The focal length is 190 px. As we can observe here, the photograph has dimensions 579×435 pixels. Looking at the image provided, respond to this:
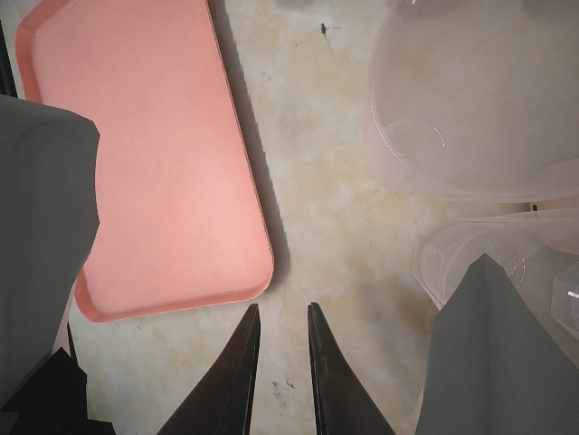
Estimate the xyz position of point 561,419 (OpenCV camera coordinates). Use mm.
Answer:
(14, 11, 10)

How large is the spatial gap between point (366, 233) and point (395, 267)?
0.035m

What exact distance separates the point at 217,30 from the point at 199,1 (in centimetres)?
3.2

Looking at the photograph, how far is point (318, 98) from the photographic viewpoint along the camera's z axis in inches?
6.29

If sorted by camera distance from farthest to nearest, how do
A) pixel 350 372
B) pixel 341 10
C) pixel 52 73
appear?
pixel 52 73 → pixel 341 10 → pixel 350 372

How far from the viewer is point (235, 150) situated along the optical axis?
178mm

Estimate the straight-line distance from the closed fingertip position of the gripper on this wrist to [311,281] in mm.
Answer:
69

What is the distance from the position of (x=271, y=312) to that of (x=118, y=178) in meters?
0.229

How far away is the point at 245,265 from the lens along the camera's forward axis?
18.2 centimetres

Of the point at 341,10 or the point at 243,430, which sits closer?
the point at 243,430

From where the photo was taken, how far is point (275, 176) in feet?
0.568

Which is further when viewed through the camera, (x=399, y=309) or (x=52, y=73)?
(x=52, y=73)

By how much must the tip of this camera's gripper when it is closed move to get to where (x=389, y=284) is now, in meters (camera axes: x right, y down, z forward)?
(0.084, 0.001, 0.049)

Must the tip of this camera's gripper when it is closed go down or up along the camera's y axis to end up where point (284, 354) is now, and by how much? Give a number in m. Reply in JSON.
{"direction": "down", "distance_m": 0.078}

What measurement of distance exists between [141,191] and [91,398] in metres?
0.295

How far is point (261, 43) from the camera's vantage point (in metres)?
0.170

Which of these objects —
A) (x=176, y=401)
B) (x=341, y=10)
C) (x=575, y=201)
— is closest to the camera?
(x=575, y=201)

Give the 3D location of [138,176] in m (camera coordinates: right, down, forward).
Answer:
(-0.167, -0.046, 0.210)

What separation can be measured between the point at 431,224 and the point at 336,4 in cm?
18.9

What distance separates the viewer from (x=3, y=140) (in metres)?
0.012

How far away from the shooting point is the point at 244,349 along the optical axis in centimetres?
7.4

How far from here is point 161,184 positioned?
20.3 cm

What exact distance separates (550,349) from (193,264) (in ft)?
0.732

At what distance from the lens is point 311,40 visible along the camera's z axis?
15.9 centimetres

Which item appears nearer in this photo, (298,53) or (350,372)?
(350,372)

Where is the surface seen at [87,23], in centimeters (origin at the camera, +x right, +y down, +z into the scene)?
(-23.3, -22.3, 21.8)

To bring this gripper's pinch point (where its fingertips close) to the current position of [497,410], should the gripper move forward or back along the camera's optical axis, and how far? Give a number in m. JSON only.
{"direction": "back", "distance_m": 0.091}
